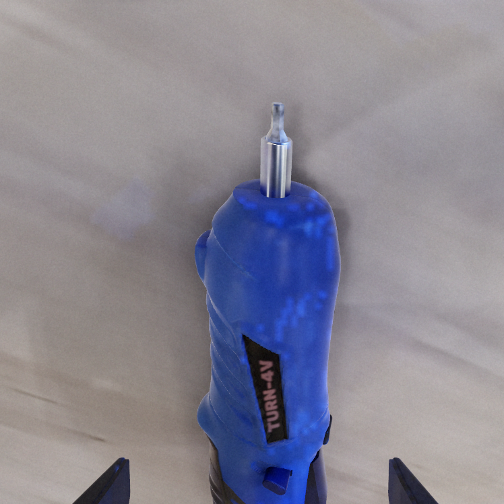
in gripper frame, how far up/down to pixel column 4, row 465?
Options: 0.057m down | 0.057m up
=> 0.057m down
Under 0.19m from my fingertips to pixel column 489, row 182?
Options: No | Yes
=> Yes
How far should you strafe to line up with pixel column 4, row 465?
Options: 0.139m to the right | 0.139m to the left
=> 0.139m to the left
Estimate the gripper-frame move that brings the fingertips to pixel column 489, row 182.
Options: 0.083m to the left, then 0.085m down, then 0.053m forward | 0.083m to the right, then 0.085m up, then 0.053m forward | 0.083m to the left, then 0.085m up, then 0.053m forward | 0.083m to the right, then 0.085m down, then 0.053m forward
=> 0.083m to the right, then 0.085m up, then 0.053m forward
